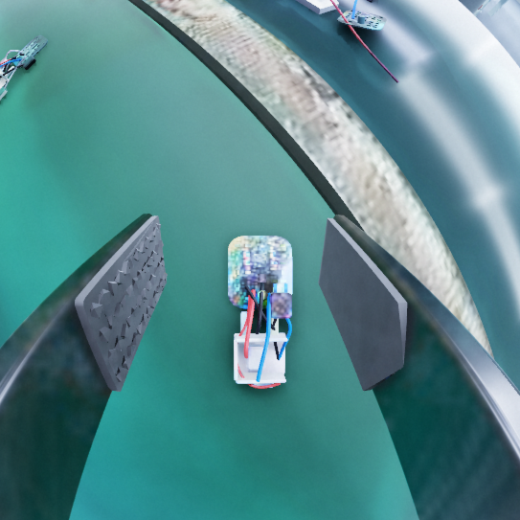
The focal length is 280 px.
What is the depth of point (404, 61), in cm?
15.7
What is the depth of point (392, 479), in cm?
16.6
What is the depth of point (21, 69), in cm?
14.9
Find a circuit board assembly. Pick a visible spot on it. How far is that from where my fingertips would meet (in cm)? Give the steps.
Where the fingertips would meet: at (242, 249), depth ≈ 9.1 cm
Circuit board assembly: at (267, 273), depth ≈ 15.8 cm
Ahead = object depth − fingertip depth = 15.8 − 9.1 = 6.7 cm
Right of the fingertips ≈ 1.2 cm
Down from the fingertips ≈ 0.7 cm
Distance = √(ahead² + right² + down²) = √(6.7² + 1.2² + 0.7²) = 6.8 cm
